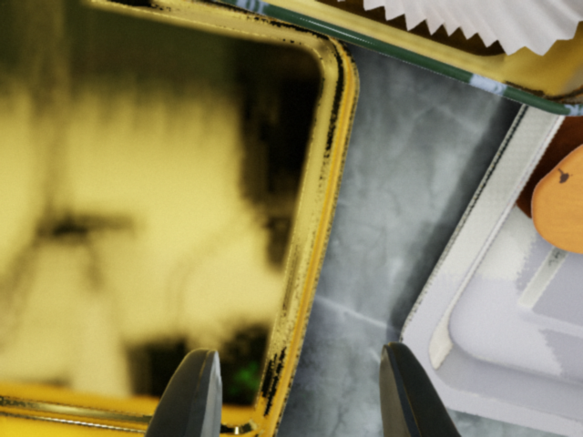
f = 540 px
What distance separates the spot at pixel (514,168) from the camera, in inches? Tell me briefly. 6.0 in.
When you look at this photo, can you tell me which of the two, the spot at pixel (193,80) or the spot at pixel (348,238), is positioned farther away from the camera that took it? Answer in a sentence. The spot at pixel (348,238) sits farther back.
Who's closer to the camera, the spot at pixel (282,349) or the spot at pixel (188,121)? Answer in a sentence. Pretty sure it's the spot at pixel (188,121).
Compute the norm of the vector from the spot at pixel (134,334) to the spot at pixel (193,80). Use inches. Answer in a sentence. My estimate is 4.0 in.
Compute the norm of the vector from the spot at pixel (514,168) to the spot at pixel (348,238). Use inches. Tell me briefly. 2.2 in
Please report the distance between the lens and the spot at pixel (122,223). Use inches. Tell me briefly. Estimated at 7.0 in.
